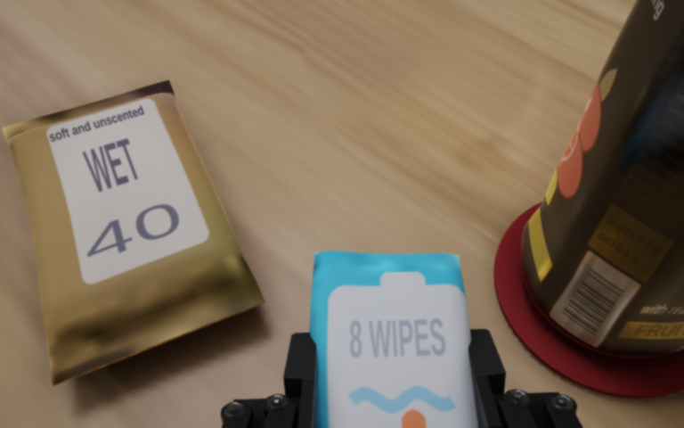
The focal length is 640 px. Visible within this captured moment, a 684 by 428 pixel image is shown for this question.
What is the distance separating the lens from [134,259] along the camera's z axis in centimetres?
23.1

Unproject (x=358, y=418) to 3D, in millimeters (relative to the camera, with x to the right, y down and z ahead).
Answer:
(4, 51, 161)

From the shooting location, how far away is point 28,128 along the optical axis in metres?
0.284

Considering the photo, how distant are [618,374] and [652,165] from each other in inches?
3.91

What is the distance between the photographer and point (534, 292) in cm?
23.8

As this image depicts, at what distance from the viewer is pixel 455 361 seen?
169 millimetres

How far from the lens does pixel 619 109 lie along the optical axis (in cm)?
17.1

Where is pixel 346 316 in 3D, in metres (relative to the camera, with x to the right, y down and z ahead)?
(0.001, 0.029, 0.180)

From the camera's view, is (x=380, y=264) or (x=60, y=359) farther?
(x=60, y=359)

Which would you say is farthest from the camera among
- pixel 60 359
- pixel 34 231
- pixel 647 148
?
pixel 34 231

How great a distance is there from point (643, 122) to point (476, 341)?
0.071 metres

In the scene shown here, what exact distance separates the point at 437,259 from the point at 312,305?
0.130 ft

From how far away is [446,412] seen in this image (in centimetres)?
16.1

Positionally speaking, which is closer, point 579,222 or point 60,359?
point 579,222

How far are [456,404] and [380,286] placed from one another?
0.130 feet

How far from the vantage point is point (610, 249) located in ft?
0.643

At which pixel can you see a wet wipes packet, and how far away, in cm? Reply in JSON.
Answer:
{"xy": [162, 224], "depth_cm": 23.9}

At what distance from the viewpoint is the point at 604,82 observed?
18.2 centimetres
